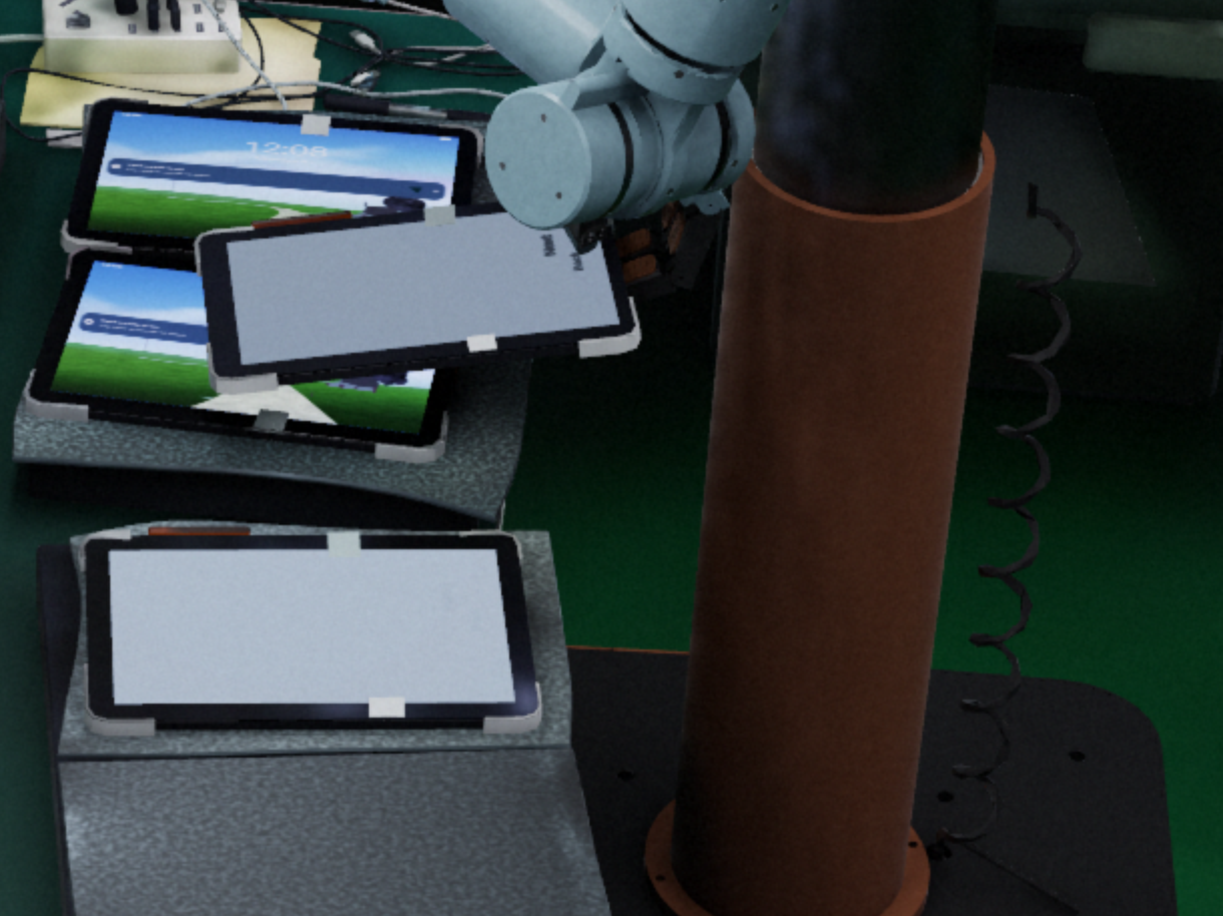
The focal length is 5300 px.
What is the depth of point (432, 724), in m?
2.836
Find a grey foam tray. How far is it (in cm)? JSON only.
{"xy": [125, 460], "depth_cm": 302.1}
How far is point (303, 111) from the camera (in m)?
3.322
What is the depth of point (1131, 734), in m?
3.690
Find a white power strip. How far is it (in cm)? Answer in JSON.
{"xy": [69, 33], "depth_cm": 342.2}
